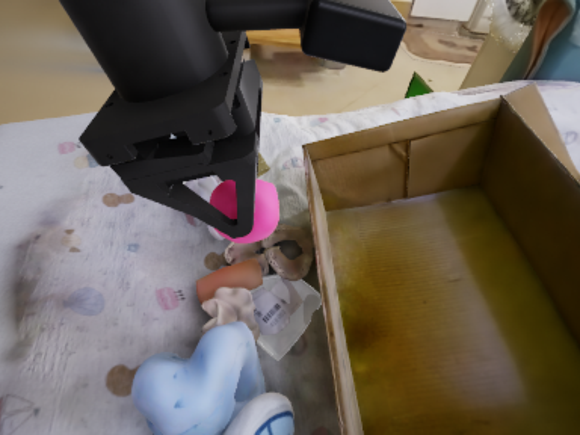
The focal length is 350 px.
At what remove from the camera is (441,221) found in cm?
35.6

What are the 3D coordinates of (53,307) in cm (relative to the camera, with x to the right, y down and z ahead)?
(-16.2, 6.2, 24.6)

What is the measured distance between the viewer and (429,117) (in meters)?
0.31

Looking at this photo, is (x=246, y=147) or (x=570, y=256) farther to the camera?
(x=570, y=256)

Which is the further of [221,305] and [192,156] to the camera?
[221,305]

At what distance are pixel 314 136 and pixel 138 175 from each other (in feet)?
1.07

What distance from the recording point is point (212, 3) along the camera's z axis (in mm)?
152

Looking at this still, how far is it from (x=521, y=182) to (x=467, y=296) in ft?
0.35

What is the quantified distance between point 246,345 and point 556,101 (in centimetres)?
57.3

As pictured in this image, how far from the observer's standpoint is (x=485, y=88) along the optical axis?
572 millimetres

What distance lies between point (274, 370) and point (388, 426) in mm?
92

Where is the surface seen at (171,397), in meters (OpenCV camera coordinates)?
(-0.060, 0.092, 0.181)

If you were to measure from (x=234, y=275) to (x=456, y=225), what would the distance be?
224mm

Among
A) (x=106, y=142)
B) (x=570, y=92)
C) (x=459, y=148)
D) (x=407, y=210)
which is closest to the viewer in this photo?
(x=106, y=142)

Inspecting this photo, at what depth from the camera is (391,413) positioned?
257 millimetres

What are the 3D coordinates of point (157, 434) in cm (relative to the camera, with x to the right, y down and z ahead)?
(-7.6, 12.5, 20.5)

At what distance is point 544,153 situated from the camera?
0.26m

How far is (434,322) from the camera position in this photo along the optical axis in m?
0.29

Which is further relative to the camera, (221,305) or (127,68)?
(221,305)

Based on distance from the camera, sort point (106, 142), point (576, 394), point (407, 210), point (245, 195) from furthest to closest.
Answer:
point (407, 210), point (576, 394), point (245, 195), point (106, 142)

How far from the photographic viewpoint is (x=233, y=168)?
0.544ft

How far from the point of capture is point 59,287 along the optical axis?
0.26 meters

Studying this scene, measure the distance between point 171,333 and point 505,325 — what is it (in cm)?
26.5
